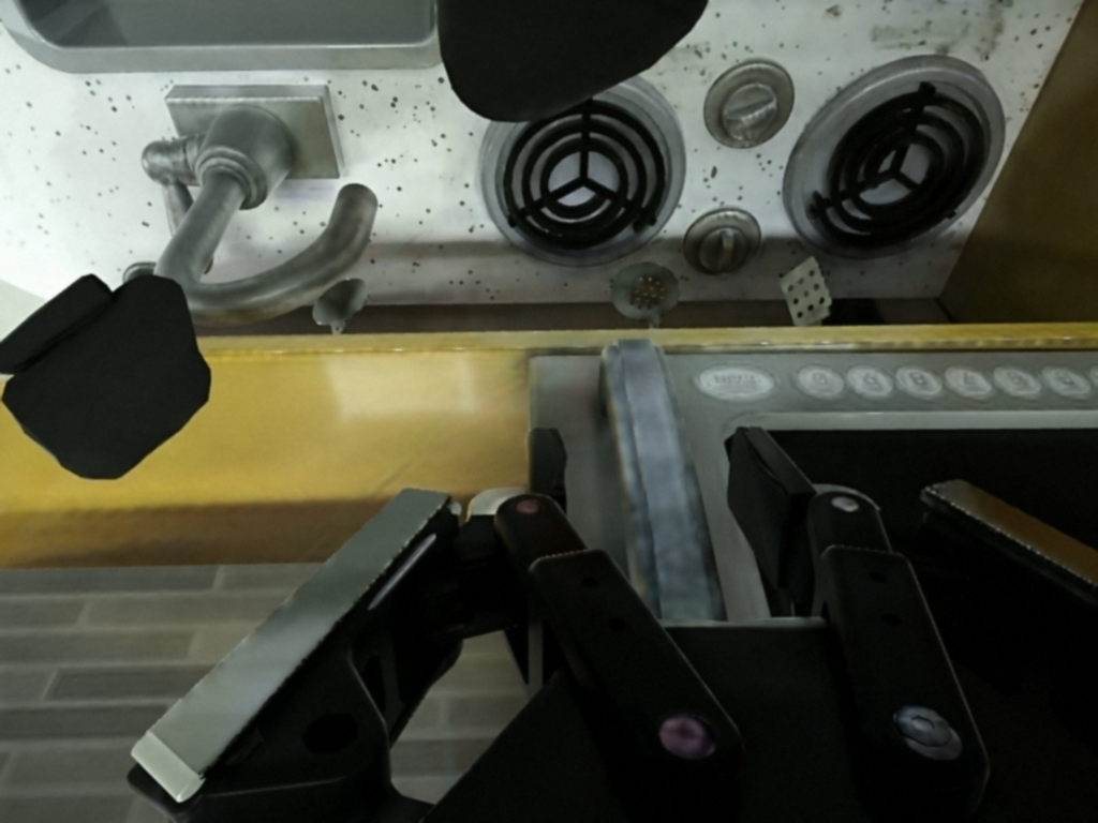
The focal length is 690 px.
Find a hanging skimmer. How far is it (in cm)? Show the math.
Pixel: (672, 296)
Opposite edges: (615, 276), (674, 306)
Size in the image = sqrt((674 - 615)^2 + (306 - 276)^2) = 66 px
Real size: about 4.3 cm
Distance = focal length * real size / size in the image = 690 * 4.3 / 66 = 45.0 cm
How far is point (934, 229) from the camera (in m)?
0.474
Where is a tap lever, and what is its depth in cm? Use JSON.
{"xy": [163, 171], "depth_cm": 38.9}
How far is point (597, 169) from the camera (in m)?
0.445
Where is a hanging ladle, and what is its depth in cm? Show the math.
Pixel: (330, 314)
Opposite edges: (321, 325), (360, 279)
Size in the image = sqrt((360 - 321)^2 + (325 - 279)^2) = 60 px
Real size: about 3.8 cm
Distance = focal length * real size / size in the image = 690 * 3.8 / 60 = 43.7 cm
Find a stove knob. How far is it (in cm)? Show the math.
Pixel: (725, 238)
Opposite edges: (702, 263), (743, 232)
Size in the image = sqrt((743 - 702)^2 + (263 - 232)^2) = 51 px
Real size: about 3.4 cm
Distance = focal length * real size / size in the image = 690 * 3.4 / 51 = 46.0 cm
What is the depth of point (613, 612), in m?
0.089
